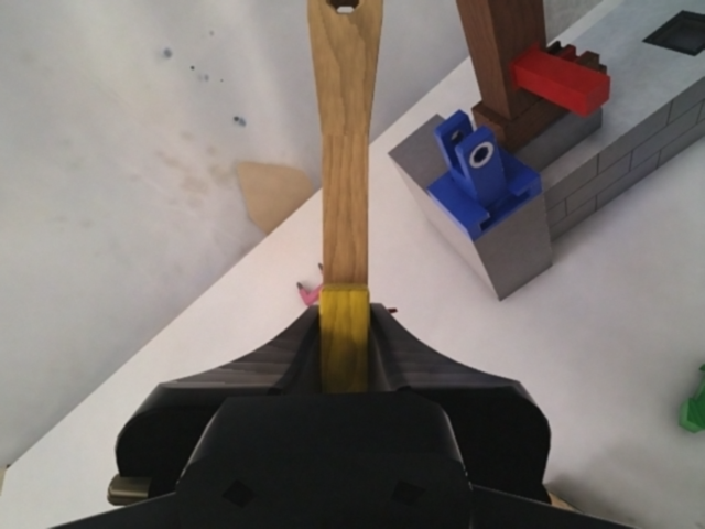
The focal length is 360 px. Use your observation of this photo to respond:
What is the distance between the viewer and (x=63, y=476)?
503 mm

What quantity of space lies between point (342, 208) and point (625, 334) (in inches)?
10.36

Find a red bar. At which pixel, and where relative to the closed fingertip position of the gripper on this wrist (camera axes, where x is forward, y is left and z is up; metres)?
[539, 69], offset (0.072, -0.104, 0.129)

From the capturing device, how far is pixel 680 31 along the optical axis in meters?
0.28

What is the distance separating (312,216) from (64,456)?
507mm

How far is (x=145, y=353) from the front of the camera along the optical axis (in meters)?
0.54

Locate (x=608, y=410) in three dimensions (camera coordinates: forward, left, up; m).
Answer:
(0.246, -0.177, -0.101)

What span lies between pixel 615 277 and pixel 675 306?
0.04m

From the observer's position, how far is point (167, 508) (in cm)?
3.3

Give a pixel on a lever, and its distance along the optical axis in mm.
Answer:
(346, 191), 108 mm

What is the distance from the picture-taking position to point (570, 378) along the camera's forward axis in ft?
0.87

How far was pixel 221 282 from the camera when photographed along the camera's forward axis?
1.741 feet

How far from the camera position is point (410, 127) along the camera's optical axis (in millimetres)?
484

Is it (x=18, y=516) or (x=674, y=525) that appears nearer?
(x=674, y=525)

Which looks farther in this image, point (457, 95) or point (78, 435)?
point (78, 435)

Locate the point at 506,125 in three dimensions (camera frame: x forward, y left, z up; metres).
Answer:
(0.235, -0.101, 0.092)

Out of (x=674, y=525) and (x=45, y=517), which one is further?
(x=45, y=517)

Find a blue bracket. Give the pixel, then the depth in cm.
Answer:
[481, 168], 20.6 cm

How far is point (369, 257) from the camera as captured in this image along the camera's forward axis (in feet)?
1.36

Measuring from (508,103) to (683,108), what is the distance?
0.15 meters
